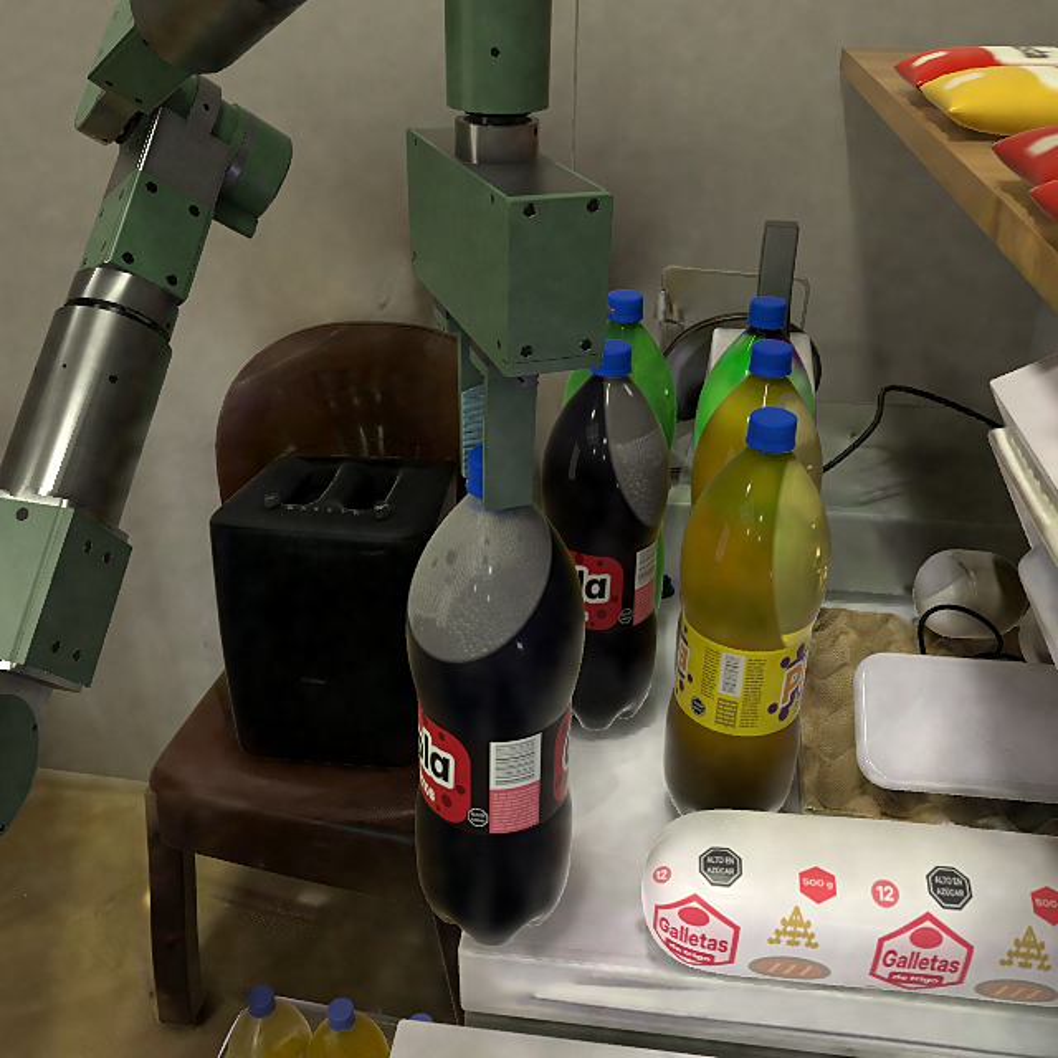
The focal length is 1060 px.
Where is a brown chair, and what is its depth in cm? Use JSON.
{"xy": [199, 786], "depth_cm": 128.5}
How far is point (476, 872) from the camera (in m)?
0.619
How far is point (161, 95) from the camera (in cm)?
57.7
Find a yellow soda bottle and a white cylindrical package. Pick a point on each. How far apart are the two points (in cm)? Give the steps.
Yellow soda bottle: pixel (772, 514), depth ≈ 65.8 cm
White cylindrical package: pixel (714, 863), depth ≈ 66.5 cm
Offset across the image ≈ 22.1 cm
Depth offset = 66.5 − 65.8 = 0.7 cm
Straight-line distance = √(offset across the image² + depth offset²) = √(22.1² + 0.7²) = 22.1 cm
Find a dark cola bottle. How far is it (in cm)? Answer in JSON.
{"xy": [495, 572], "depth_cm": 53.0}
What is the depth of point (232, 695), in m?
1.291
